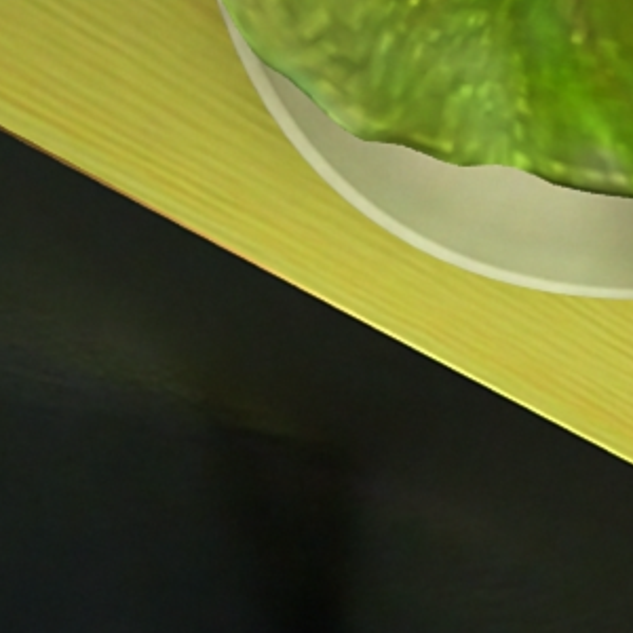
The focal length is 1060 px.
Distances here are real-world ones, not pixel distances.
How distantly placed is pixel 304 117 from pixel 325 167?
1.0 cm

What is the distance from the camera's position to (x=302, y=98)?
0.703 ft

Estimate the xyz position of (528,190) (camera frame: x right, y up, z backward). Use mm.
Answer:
(47, 28, -257)

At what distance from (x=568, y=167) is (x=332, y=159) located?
0.049 metres

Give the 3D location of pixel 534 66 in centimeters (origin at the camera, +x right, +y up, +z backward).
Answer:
(4.3, 4.9, -22.8)

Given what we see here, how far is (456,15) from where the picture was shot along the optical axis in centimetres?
21.5

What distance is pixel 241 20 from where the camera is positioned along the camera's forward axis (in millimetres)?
177

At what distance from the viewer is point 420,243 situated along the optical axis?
9.11 inches

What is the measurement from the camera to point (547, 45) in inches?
8.94

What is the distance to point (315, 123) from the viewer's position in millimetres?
216

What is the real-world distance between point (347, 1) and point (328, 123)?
3.2 centimetres

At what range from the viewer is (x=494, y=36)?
0.731 ft

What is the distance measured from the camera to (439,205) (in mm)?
241

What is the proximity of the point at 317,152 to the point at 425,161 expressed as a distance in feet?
0.131

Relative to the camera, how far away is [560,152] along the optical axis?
229mm

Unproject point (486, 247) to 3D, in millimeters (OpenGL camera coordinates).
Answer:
(36, 14, -242)
